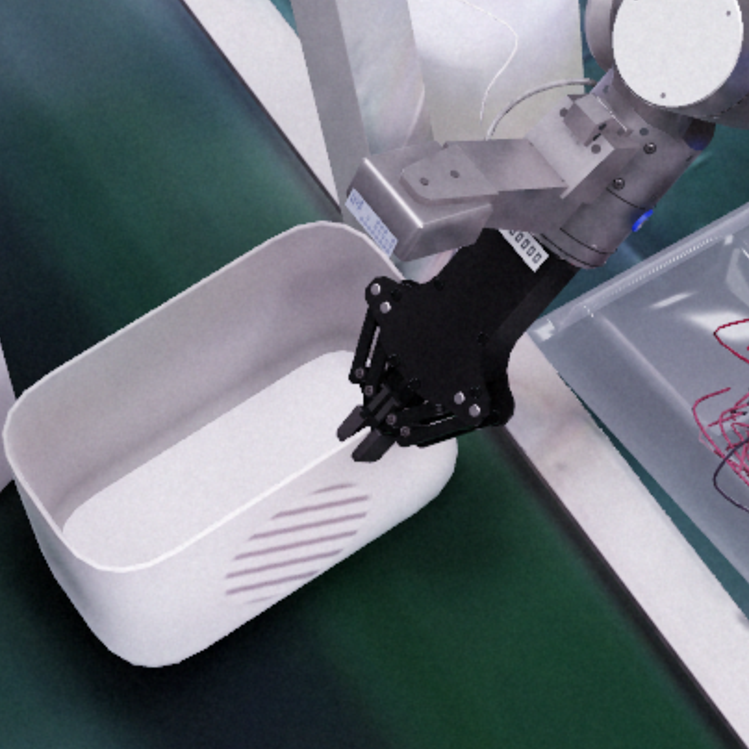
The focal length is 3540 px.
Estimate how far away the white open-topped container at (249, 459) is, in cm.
174.7
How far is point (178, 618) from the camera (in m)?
1.684
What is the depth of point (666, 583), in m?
1.751
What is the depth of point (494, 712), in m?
1.719
